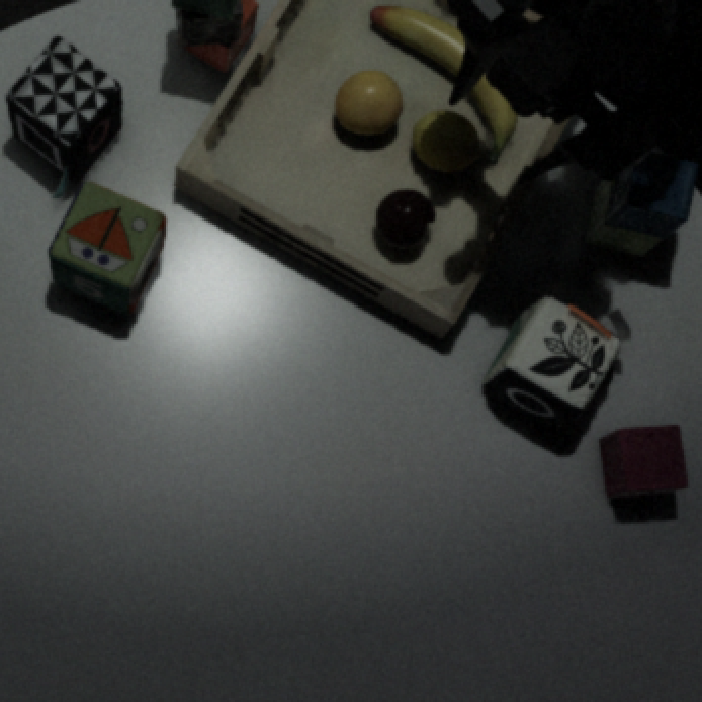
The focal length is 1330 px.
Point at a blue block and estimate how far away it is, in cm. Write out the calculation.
Location: (660, 197)
Edge pixels: (642, 232), (663, 154)
Size in pixels = √((663 - 642)² + (232 - 154)²) = 81 px
Real size ≈ 6.9 cm
Depth = focal length · real size / size in pixels = 1330 · 6.9 / 81 = 113.3 cm
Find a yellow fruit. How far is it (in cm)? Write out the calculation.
Location: (433, 132)
Edge pixels: (412, 140), (479, 140)
Size in pixels = 479 - 412 = 67 px
Real size ≈ 5.9 cm
Depth = focal length · real size / size in pixels = 1330 · 5.9 / 67 = 117.1 cm
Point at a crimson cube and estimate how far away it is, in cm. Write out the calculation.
Location: (640, 462)
Edge pixels: (603, 467), (683, 455)
Size in pixels = √((683 - 603)² + (467 - 455)²) = 81 px
Real size ≈ 6.8 cm
Depth = focal length · real size / size in pixels = 1330 · 6.8 / 81 = 111.7 cm
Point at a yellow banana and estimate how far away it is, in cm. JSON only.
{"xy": [448, 51], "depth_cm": 121.4}
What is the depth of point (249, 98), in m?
1.231
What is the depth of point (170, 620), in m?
1.129
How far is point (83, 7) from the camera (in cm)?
124.9
